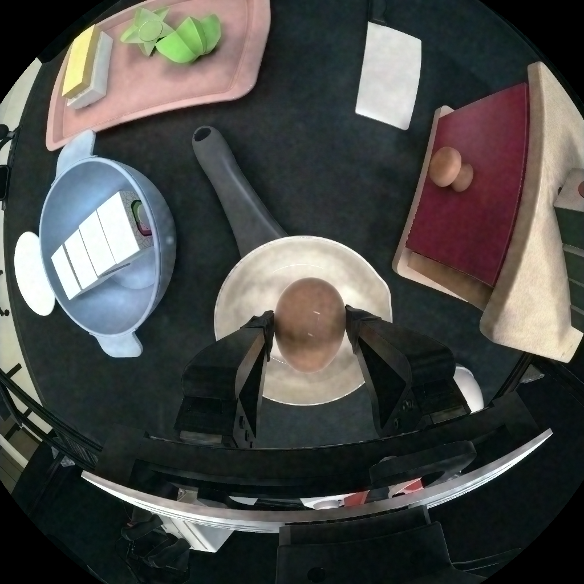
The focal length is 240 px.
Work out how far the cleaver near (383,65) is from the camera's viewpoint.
0.114 m.
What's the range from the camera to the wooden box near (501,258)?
0.072 m.
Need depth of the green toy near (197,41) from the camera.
0.083 m.
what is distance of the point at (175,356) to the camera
0.198 m.
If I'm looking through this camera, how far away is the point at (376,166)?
0.149 m.
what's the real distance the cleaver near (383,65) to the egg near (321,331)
0.200 m.
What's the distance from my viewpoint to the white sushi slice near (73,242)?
0.108 m.
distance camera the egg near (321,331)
0.120 m.
